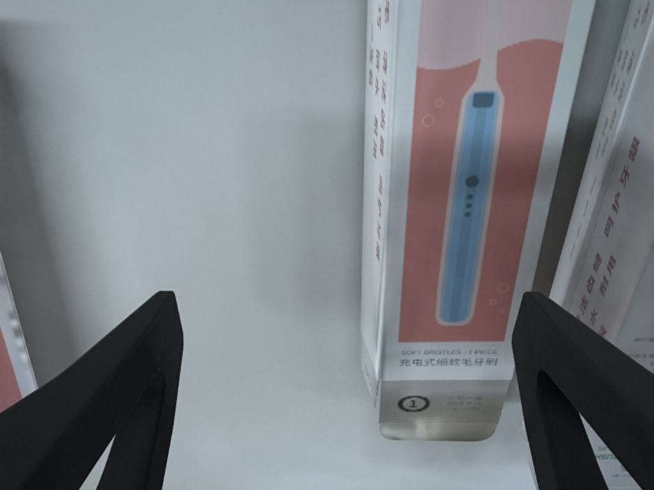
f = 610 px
1. How far is the box located at x=640, y=43 from pixel x=630, y=209? (in millimeters) Reply in plain English.
Approximately 43 millimetres.
2. Which is further into the scene, pixel x=594, y=219 or the box located at x=640, y=43? Reply in plain English.
Pixel x=594, y=219 is farther.
3. What is the distance between the camera and pixel x=457, y=368? (in millimeters) Reply in plain English.
Roughly 214 millimetres from the viewpoint.
